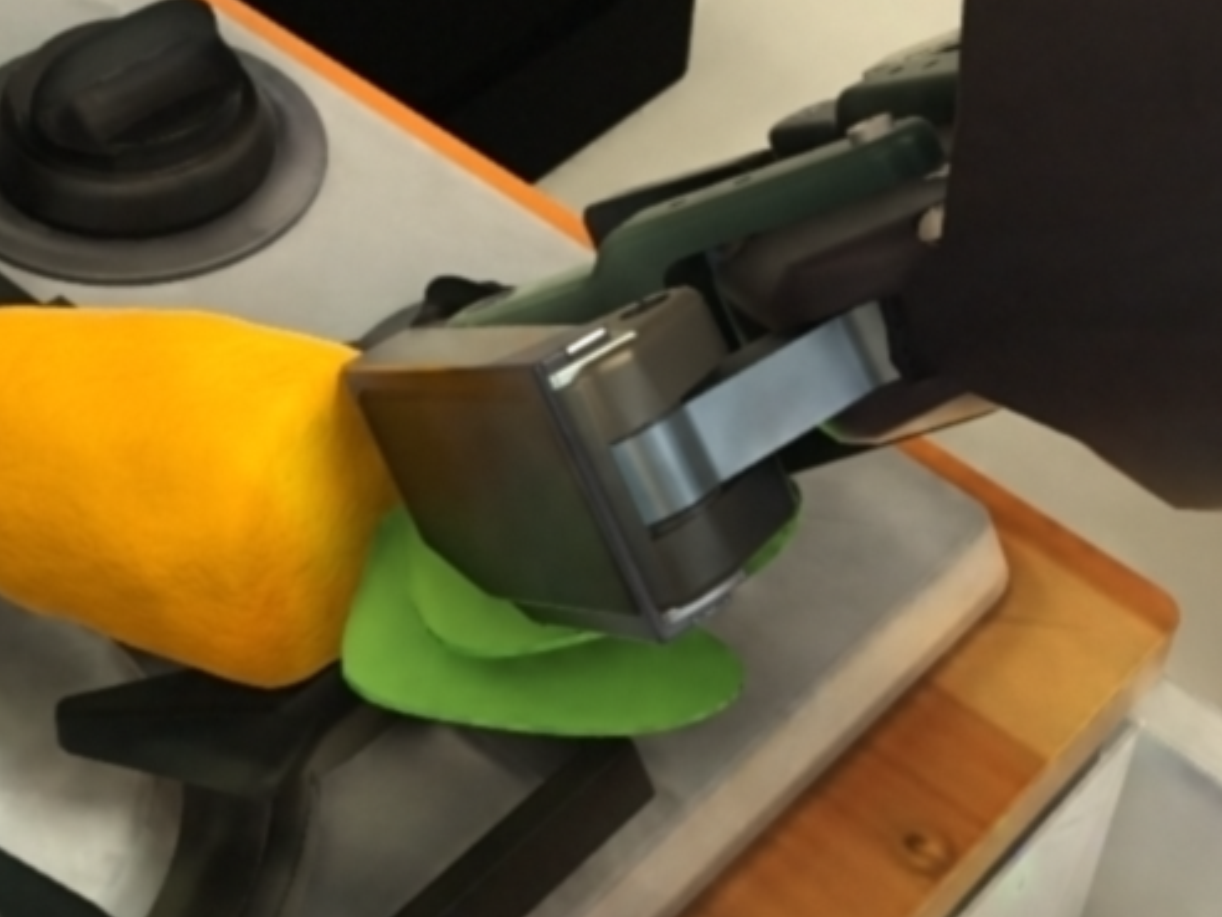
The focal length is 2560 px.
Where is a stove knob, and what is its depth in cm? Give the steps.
Position in the image: (172, 125)
Opposite edges: (0, 195), (247, 72)
Apparent size = √((247 - 0)² + (195 - 72)²) = 276 px
Physical size ≈ 4.1 cm
Distance = focal length × physical size / apparent size = 2560 × 4.1 / 276 = 38.0 cm
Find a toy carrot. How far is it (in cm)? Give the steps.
Position in the image: (45, 443)
Opposite edges: (139, 648), (222, 316)
Apparent size = √((222 - 139)² + (648 - 316)²) = 342 px
Physical size ≈ 3.9 cm
Distance = focal length × physical size / apparent size = 2560 × 3.9 / 342 = 29.2 cm
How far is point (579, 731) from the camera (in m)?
0.28
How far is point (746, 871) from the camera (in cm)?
33.6
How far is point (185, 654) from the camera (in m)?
0.29
